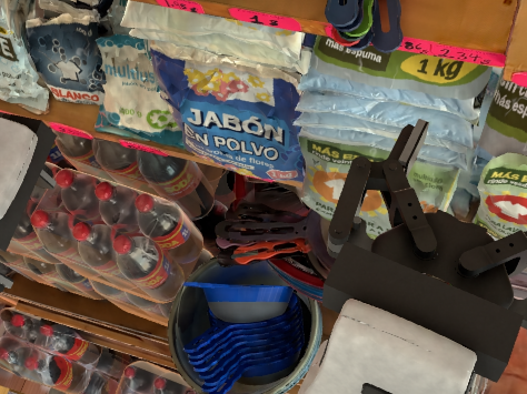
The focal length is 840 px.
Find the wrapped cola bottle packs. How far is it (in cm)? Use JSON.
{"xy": [90, 233], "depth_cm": 127.1}
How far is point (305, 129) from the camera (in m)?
0.889
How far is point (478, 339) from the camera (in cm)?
37.9
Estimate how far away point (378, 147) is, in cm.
88.6
